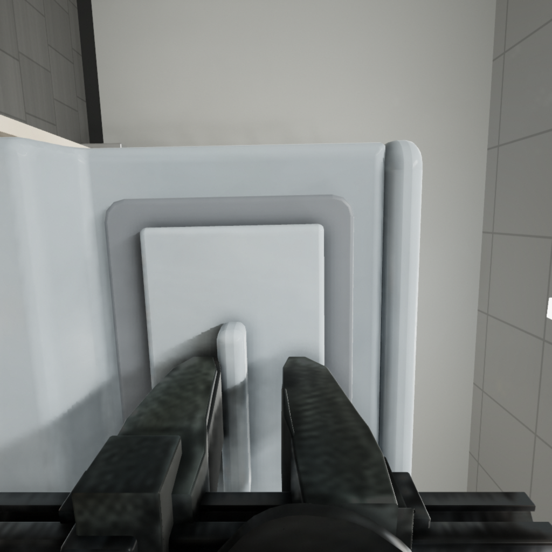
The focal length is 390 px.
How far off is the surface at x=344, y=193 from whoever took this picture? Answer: Maybe 109 millimetres.
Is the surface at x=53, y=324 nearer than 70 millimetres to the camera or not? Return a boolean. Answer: False
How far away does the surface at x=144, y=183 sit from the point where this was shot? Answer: Close to 108 millimetres.
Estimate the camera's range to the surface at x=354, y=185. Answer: Roughly 108 millimetres from the viewpoint.
